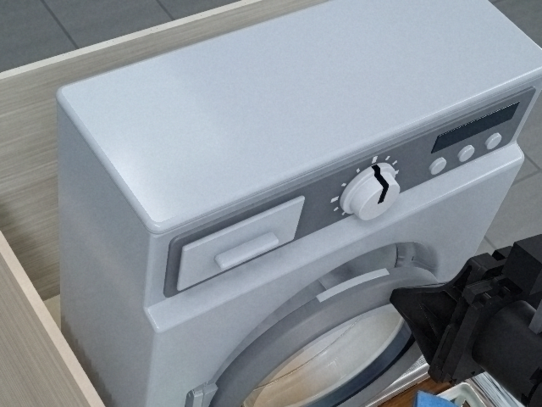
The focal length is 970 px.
[INFO] the surface at (x=539, y=170) z distance from camera: 264.3 centimeters
[INFO] distance camera to the washing machine dial at (x=371, y=191): 71.3 centimeters
[INFO] viewer distance to the washing machine soap drawer at (x=203, y=260): 66.6 centimeters
